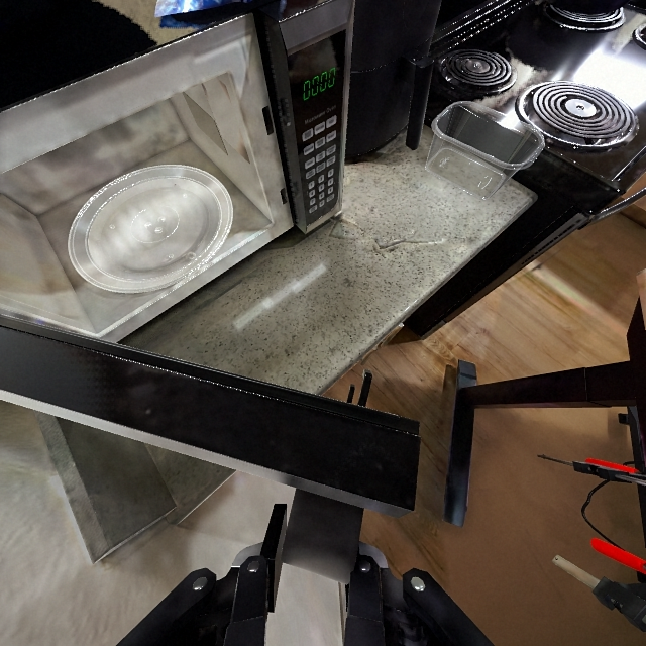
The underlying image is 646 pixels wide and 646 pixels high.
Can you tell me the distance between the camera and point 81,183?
17.00 inches

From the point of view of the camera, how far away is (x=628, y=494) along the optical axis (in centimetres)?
102.5

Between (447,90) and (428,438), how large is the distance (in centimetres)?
124.9

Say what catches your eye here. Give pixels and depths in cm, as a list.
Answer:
- oven door [529,252]: 57.8 cm
- clear plastic container [468,130]: 49.9 cm
- air fryer basket [373,106]: 43.8 cm
- glass microwave turntable [179,236]: 39.7 cm

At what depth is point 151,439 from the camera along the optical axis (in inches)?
3.67

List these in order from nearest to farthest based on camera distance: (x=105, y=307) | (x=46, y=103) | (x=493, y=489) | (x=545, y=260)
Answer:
(x=46, y=103) → (x=105, y=307) → (x=493, y=489) → (x=545, y=260)

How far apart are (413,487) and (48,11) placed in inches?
15.05

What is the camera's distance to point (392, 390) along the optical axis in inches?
46.90

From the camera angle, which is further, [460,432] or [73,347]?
[460,432]

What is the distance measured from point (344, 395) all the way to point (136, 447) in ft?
3.145

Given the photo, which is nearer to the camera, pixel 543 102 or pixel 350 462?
pixel 350 462

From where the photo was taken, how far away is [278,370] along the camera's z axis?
0.373 metres

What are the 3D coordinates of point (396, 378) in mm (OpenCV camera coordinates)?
(380, 286, 1212)

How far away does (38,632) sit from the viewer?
0.538 feet

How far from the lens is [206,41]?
0.648ft

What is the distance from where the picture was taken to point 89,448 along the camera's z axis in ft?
0.871

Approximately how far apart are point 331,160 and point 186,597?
42.1 centimetres

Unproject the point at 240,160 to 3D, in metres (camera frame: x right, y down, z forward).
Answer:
(-0.121, -0.238, 0.343)
